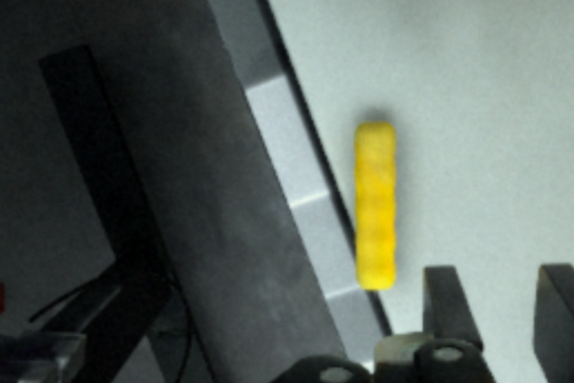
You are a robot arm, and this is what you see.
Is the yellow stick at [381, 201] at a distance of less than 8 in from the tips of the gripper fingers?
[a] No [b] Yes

b

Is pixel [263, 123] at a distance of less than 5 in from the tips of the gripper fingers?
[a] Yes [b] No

b

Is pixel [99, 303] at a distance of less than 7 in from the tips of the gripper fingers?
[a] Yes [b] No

b

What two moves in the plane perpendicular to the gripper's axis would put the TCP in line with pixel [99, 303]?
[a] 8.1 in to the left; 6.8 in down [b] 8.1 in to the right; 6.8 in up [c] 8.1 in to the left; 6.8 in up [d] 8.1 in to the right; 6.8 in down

a

